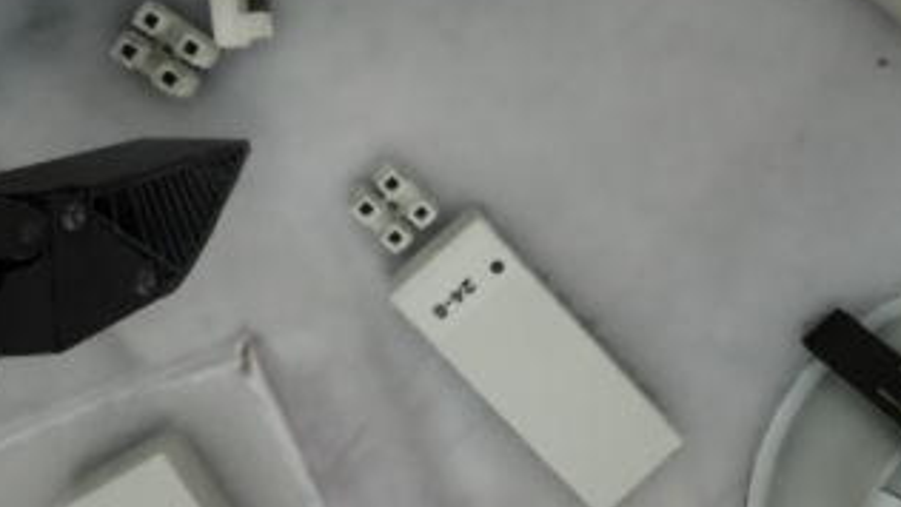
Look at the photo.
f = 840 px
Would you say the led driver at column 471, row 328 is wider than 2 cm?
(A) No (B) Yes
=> B
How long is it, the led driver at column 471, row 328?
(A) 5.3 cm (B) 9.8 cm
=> B
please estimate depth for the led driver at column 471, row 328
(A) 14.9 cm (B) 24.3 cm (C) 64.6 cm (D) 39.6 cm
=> B
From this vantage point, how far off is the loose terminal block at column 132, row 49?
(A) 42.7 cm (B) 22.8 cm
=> B
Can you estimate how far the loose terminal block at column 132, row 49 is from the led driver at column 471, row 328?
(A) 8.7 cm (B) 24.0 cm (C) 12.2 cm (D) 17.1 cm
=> C
